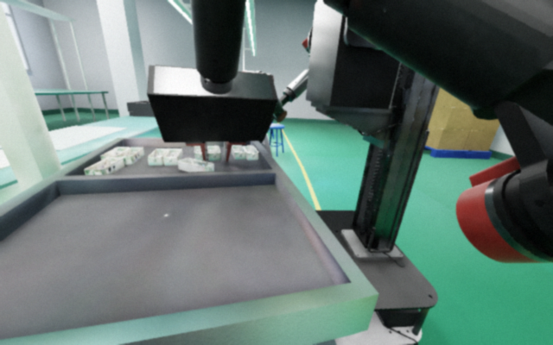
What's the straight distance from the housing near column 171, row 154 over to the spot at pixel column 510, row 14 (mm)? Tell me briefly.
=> Close to 435 mm.
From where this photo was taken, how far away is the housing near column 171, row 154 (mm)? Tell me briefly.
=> Around 407 mm.
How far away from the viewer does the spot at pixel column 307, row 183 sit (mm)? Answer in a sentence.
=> The depth is 2243 mm.
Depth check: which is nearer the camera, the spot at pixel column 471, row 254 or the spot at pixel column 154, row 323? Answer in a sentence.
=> It's the spot at pixel column 154, row 323.
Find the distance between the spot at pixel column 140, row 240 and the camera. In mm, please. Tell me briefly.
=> Around 188 mm.
